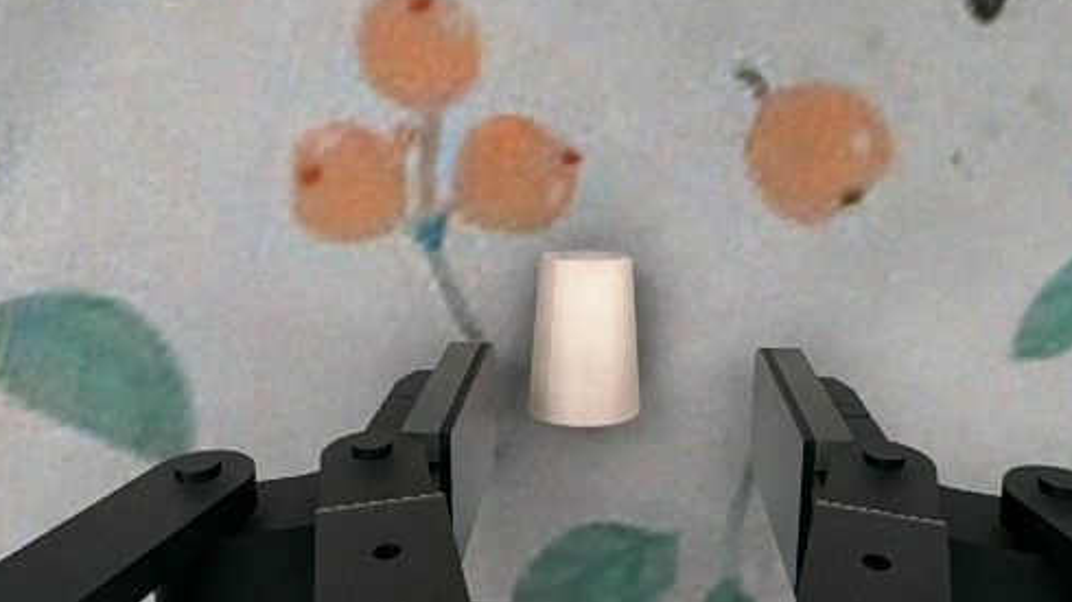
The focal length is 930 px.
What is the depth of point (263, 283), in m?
0.171
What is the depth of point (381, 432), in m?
0.112
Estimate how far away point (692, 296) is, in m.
0.168
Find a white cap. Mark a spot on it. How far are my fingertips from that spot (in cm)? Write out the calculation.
Where the fingertips would meet: at (623, 411), depth ≈ 15.1 cm
White cap: at (593, 309), depth ≈ 15.2 cm
Ahead = object depth - fingertip depth = 15.2 - 15.1 = 0.1 cm
Right of the fingertips ≈ -0.5 cm
Down from the fingertips ≈ -1.6 cm
Total distance = √(ahead² + right² + down²) = √(0.1² + (-0.5)² + (-1.6)²) = 1.7 cm
